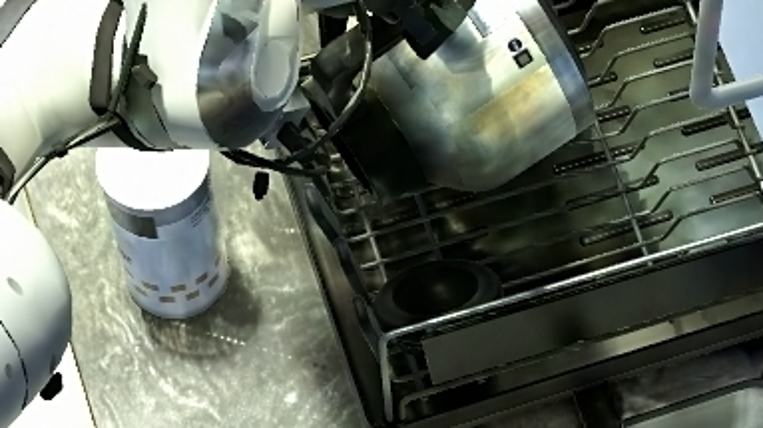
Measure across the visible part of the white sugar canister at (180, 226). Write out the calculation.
Real span ≈ 7.3 cm
Edges: (115, 238), (220, 219)
Apparent span = √((220 − 115)² + (238 − 219)²) = 107 px
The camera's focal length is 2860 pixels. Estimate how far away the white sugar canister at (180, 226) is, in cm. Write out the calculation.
Depth = focal length × real span / apparent span = 2860 × 7.3 / 107 = 195.1 cm
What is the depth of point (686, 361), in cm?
205.6
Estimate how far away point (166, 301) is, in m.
2.027
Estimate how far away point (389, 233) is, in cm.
208.0
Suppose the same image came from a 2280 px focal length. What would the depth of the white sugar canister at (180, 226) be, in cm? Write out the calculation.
Depth = focal length × real span / apparent span = 2280 × 7.3 / 107 = 155.6 cm
